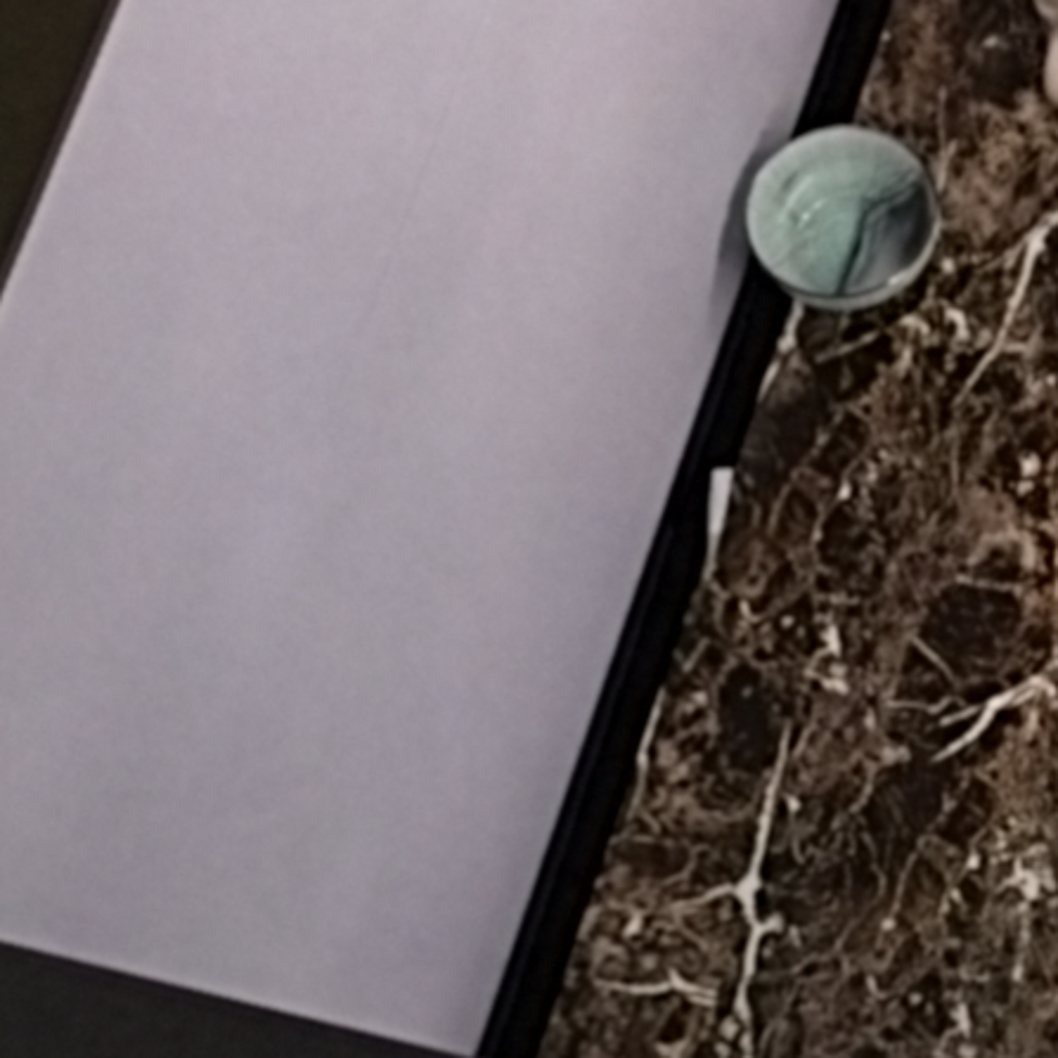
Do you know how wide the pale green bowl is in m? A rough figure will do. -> 0.1
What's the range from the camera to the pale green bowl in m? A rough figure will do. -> 3.2
